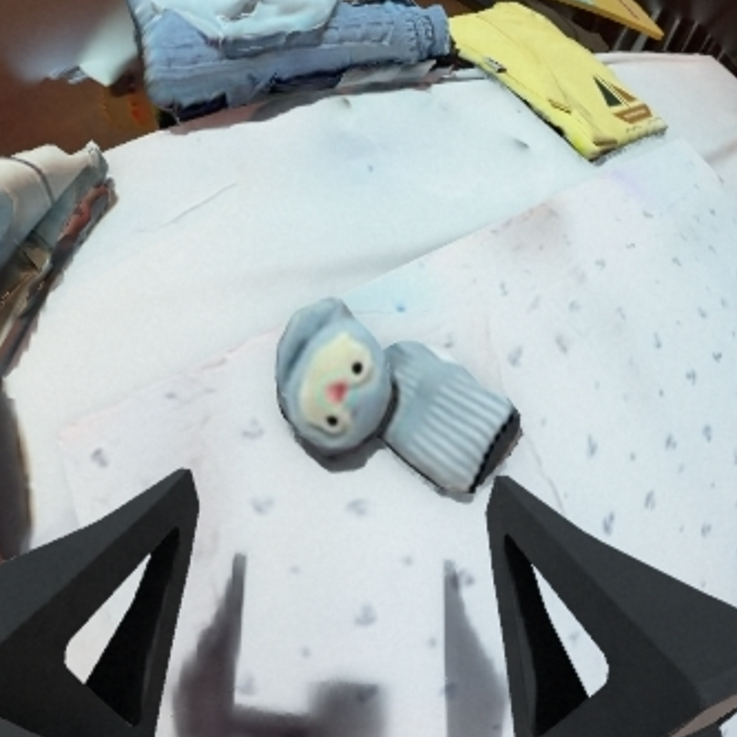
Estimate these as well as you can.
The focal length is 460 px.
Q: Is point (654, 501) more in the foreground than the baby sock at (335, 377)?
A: No
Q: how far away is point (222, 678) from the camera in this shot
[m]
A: It's roughly 0.148 meters from the lens.
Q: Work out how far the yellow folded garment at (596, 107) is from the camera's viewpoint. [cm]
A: It's about 30.4 centimeters away.
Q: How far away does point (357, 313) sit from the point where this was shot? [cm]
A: The depth is 21.3 centimeters.
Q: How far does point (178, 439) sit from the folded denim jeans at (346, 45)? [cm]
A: 25.2 centimeters or so.
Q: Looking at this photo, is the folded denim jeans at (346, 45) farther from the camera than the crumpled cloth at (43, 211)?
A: Yes
